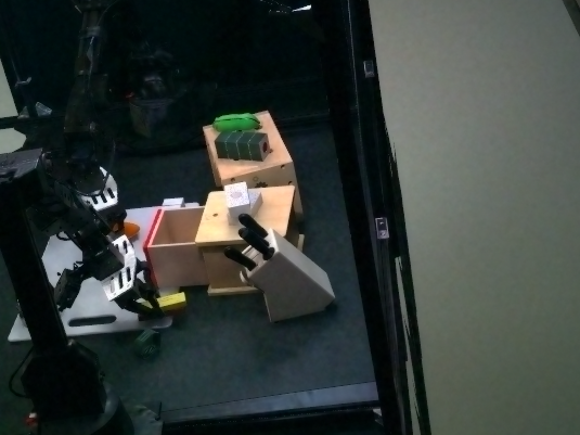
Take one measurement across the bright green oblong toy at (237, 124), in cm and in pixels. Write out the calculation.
True size ≈ 8.3 cm
Edges: (212, 126), (257, 123)
Size in pixels = √((257 − 212)² + (126 − 123)²) = 45 px
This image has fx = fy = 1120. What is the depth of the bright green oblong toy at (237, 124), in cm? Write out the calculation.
Distance = focal length × true size ÷ size in pixels = 1120 × 8.3 ÷ 45 = 206.6 cm
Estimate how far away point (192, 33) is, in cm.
243.5
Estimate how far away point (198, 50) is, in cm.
245.8
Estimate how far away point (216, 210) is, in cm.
187.0
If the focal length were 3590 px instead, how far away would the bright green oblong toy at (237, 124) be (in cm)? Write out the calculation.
Distance = focal length × true size ÷ size in pixels = 3590 × 8.3 ÷ 45 = 662.2 cm
